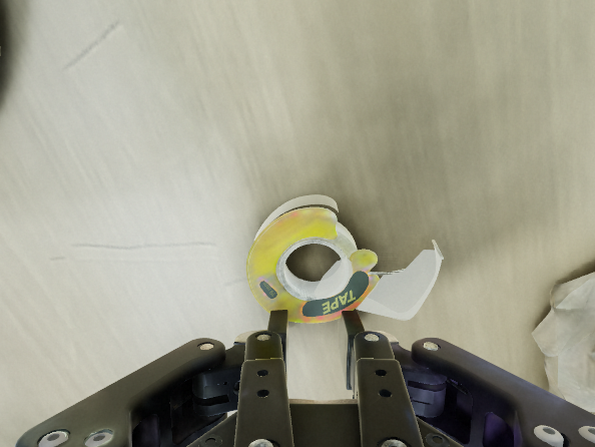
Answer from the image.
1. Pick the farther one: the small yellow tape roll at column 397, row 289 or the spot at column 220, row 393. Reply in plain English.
The small yellow tape roll at column 397, row 289, by depth.
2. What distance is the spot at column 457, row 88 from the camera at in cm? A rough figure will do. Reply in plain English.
14 centimeters, roughly.
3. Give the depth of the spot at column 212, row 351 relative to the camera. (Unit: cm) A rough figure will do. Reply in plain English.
The spot at column 212, row 351 sits about 12 centimeters away.
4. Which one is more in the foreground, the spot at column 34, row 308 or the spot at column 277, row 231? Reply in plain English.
The spot at column 277, row 231.
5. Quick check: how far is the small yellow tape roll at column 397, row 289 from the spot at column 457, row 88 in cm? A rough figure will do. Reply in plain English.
I'd say 8 centimeters.
